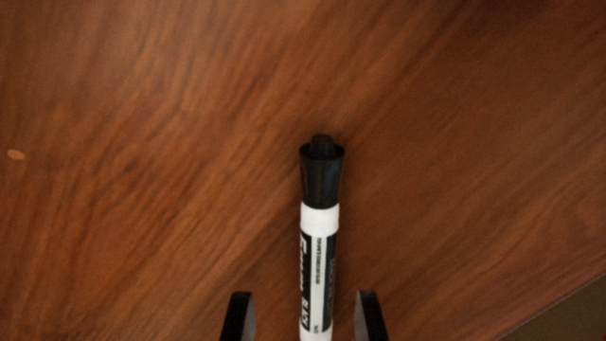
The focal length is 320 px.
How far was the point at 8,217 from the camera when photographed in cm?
15.4

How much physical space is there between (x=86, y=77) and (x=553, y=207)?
8.16 inches

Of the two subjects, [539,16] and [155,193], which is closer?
[539,16]

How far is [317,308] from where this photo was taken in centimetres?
15.7

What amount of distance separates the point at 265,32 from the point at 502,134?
10.3 cm

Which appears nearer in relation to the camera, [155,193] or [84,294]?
[155,193]

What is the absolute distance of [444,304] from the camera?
18.0 centimetres

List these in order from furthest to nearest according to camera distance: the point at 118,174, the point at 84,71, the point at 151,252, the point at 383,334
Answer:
the point at 151,252, the point at 118,174, the point at 84,71, the point at 383,334

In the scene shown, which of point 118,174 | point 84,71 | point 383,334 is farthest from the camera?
point 118,174

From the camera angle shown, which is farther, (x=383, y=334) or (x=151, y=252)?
(x=151, y=252)

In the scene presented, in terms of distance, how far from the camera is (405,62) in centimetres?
11.8

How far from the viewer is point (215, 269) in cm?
16.9

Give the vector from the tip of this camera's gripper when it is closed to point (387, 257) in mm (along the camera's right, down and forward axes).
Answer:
(43, -7, 41)

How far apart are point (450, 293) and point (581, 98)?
0.367ft

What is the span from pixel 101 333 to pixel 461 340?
22.0cm

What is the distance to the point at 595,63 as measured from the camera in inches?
4.64

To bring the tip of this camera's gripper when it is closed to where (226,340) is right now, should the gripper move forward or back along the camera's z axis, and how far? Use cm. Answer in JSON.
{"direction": "back", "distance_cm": 2.4}

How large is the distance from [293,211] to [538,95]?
0.363 ft

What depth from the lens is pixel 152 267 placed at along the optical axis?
0.553 ft

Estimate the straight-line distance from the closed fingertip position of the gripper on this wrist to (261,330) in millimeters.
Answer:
86

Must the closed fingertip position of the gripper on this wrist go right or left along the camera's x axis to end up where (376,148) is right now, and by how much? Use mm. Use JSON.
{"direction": "right", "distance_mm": 31}

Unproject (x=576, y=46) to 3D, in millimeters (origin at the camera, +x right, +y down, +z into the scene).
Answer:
(98, -44, 115)

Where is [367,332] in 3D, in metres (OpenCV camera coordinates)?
(0.020, 0.051, 0.101)

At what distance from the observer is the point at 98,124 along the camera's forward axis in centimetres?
13.1

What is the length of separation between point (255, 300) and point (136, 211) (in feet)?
0.262

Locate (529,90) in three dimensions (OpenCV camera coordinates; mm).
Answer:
(87, -31, 123)

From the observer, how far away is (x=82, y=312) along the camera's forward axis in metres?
0.186
